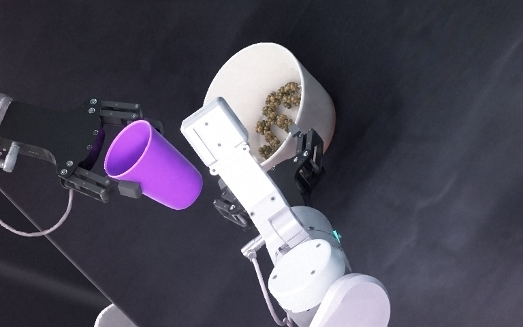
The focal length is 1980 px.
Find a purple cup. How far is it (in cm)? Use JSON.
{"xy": [131, 157], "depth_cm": 190.9}
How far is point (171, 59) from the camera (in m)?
2.10
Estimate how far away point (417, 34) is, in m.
1.88
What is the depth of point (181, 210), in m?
2.03
